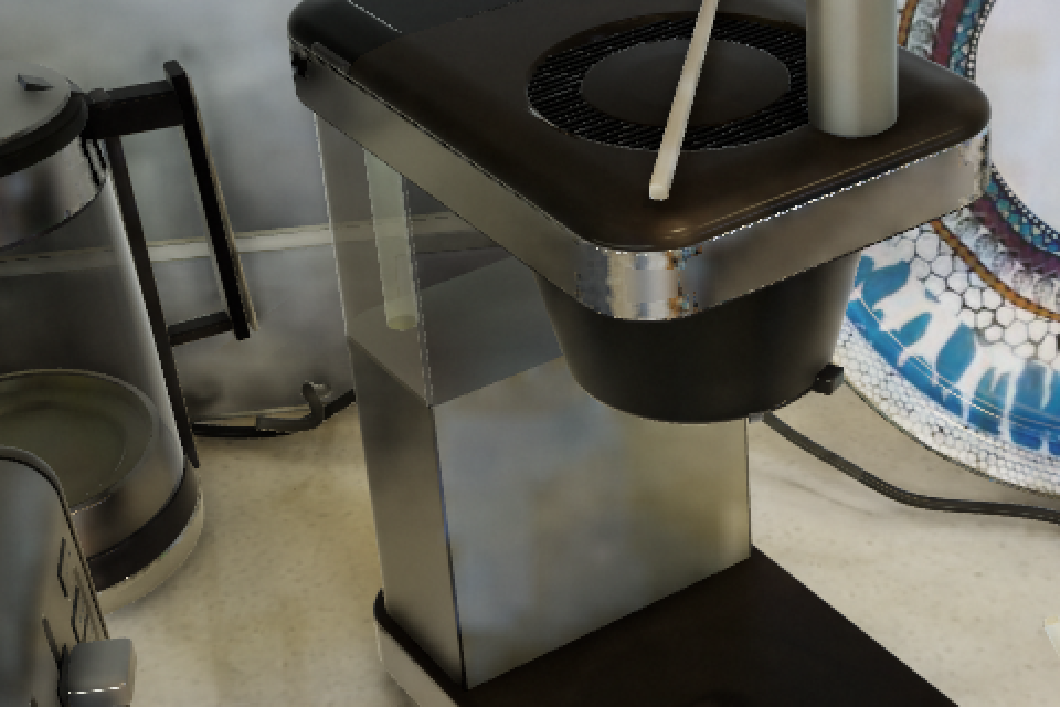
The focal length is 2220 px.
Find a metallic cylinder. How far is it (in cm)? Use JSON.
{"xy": [855, 18], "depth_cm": 74.9}
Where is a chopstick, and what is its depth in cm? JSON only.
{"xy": [679, 118], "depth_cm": 77.0}
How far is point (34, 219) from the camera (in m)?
1.024
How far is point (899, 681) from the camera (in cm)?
98.4
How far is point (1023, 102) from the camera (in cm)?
114.8
